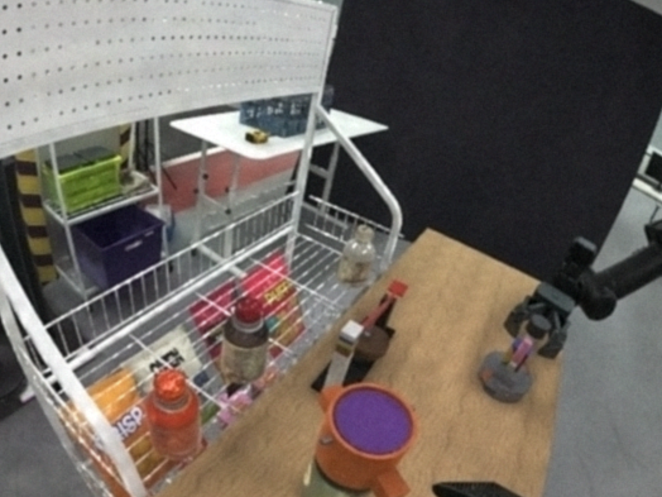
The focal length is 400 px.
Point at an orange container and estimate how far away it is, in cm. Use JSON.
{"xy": [363, 464], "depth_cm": 27.6}
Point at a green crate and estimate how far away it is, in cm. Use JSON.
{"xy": [97, 175], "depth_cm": 159.7}
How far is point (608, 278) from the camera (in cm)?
67.7
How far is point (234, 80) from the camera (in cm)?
57.7
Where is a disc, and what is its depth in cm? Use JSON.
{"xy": [356, 423], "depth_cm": 29.7}
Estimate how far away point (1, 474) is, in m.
0.954
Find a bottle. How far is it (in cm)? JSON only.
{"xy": [250, 367], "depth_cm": 54.8}
